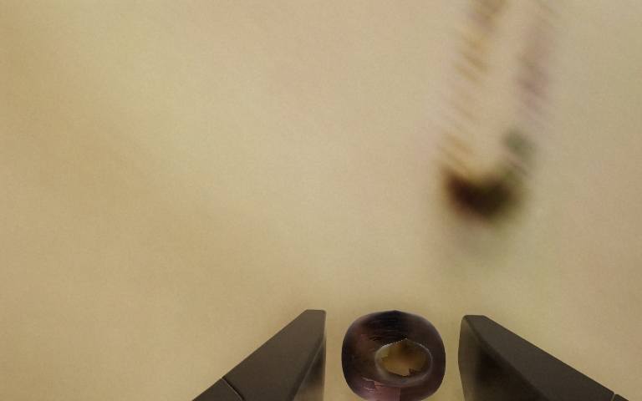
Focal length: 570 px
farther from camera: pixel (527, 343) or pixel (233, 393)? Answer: pixel (527, 343)
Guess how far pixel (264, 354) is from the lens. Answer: 84 millimetres
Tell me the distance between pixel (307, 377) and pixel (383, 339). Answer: 19 millimetres
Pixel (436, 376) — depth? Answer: 97 millimetres
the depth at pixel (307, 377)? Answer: 79 millimetres
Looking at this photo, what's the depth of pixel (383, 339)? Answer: 94 millimetres
